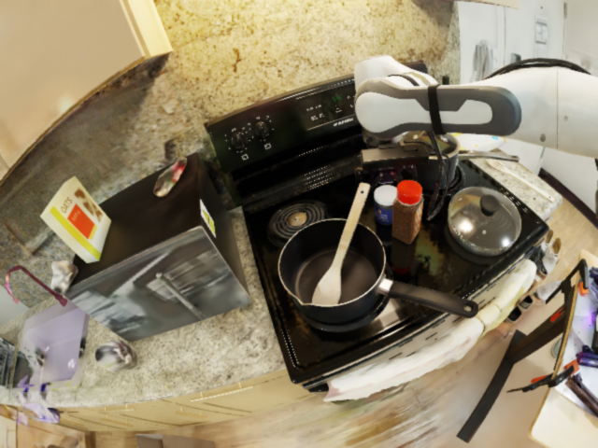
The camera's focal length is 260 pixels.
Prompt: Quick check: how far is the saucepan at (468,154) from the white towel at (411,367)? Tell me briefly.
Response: Roughly 56.6 cm.

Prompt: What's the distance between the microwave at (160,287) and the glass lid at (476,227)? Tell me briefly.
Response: 73.2 cm or so.

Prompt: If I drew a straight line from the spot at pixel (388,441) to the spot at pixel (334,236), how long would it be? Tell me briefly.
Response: Around 110.3 cm, point to point.

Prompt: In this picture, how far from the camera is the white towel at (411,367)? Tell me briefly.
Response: 43.9 cm.

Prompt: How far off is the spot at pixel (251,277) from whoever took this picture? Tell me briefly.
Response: 69.7 cm, roughly.

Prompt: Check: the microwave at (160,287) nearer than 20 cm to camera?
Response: no

